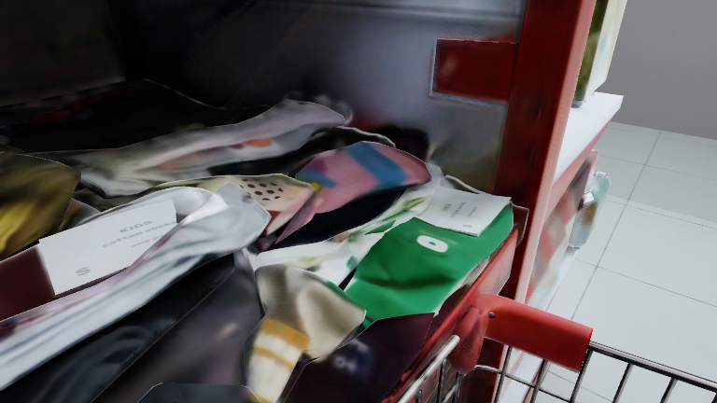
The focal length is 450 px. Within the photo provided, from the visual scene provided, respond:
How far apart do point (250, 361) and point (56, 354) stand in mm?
73

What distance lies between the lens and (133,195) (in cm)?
31.8

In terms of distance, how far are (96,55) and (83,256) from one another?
1.818 feet

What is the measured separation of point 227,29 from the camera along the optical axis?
0.561 metres

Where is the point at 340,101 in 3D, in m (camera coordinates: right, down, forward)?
(-0.020, -0.112, 0.495)

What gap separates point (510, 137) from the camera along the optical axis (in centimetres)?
37.2

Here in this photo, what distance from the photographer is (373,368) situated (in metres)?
0.224

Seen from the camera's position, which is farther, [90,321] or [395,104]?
[395,104]

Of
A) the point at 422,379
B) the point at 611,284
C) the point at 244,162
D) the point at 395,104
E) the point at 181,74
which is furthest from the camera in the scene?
the point at 611,284

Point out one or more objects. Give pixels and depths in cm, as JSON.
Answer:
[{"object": "pale socks", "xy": [281, 127], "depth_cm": 44.7}, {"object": "wire shopping cart", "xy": [563, 347], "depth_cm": 28.2}]

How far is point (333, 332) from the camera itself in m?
0.228

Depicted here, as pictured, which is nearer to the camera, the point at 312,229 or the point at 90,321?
the point at 90,321

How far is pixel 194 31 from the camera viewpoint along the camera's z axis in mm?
602

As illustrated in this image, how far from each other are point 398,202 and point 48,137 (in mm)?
440

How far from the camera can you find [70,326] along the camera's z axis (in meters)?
0.160

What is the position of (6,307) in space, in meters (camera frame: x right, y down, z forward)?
(-0.135, 0.041, 0.171)

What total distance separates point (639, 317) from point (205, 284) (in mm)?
1555

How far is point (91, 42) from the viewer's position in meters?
0.623
